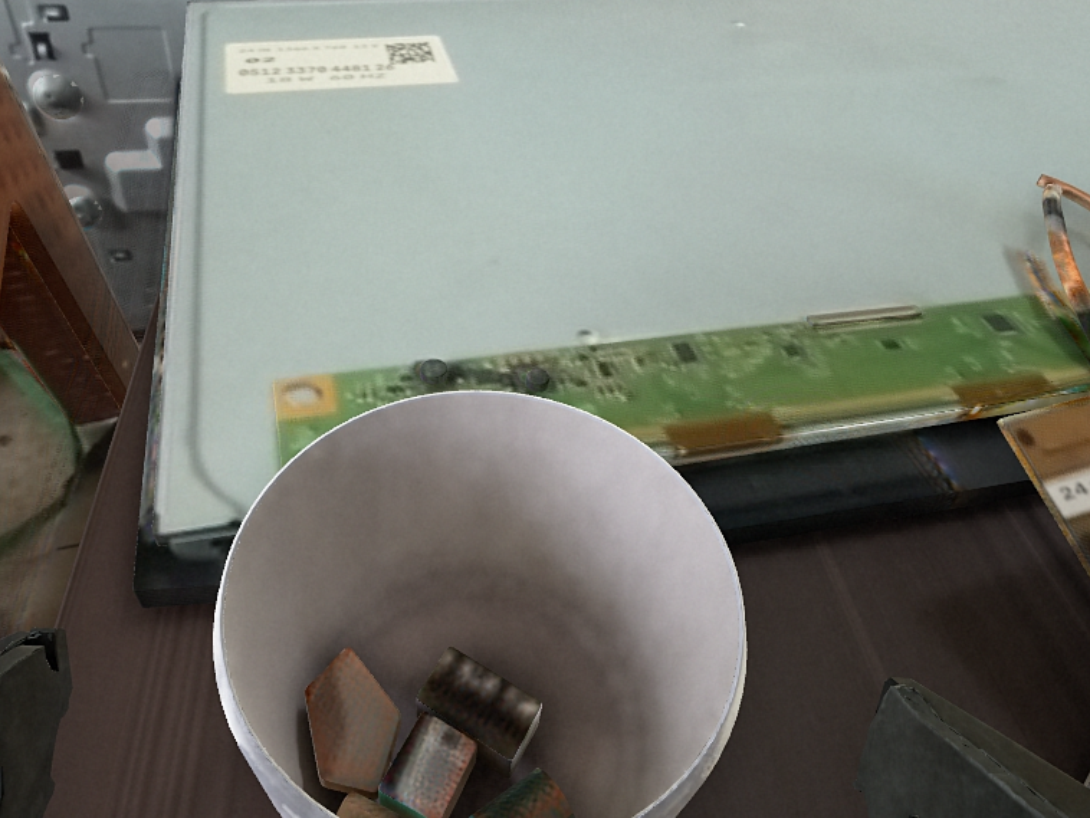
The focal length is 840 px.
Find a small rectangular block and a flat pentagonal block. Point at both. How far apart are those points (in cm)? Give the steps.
Small rectangular block: pixel (439, 746), depth ≈ 14.5 cm
Flat pentagonal block: pixel (335, 700), depth ≈ 15.4 cm
Gap in the image plane ≈ 2.0 cm
Depth gap = 15.4 - 14.5 = 0.9 cm
Straight-line distance = √(gap in the image plane² + depth gap²) = √(2.0² + 0.9²) = 2.2 cm
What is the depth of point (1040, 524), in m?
0.21
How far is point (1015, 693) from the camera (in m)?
0.18
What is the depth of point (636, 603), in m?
0.17
